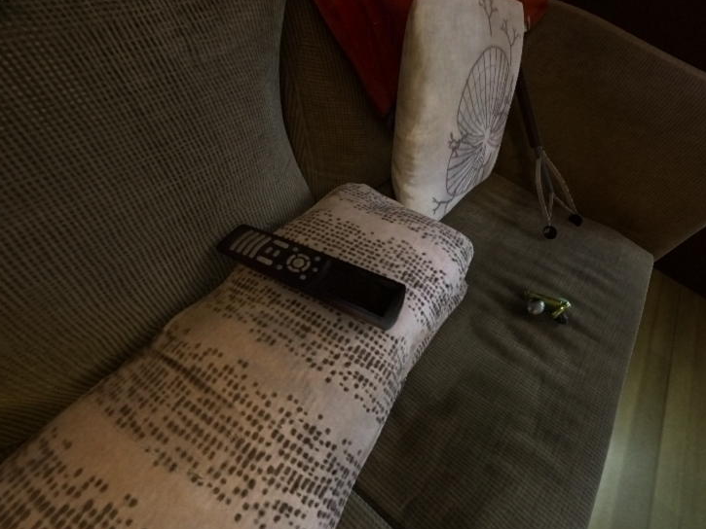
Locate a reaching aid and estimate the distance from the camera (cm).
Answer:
(534, 139), 67.6 cm

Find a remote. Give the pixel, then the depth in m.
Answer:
(312, 268), 0.361 m

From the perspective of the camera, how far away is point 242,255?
14.71 inches

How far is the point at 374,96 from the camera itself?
1.661 ft

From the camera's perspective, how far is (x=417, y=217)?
47.1 cm

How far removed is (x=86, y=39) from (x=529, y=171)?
0.860 meters

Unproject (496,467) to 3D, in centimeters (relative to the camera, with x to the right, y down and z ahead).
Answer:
(20.5, 28.4, 41.8)

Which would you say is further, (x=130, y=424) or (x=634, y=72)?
(x=634, y=72)

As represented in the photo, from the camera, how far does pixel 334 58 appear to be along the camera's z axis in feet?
1.570

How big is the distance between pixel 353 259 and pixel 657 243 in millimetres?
773

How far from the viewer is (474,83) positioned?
0.505 meters

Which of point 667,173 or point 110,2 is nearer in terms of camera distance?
point 110,2

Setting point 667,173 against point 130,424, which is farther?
point 667,173

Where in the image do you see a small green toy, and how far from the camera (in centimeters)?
(540, 299), 55.6 centimeters

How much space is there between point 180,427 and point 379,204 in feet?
1.245

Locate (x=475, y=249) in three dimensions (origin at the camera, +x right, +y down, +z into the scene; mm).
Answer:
(276, -34, 656)

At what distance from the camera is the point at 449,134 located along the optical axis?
53.4cm

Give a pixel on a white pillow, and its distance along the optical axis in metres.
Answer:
(450, 96), 0.477 metres

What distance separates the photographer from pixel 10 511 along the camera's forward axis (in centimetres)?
25.9

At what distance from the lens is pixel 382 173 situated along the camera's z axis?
0.674 m

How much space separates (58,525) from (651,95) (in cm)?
100.8
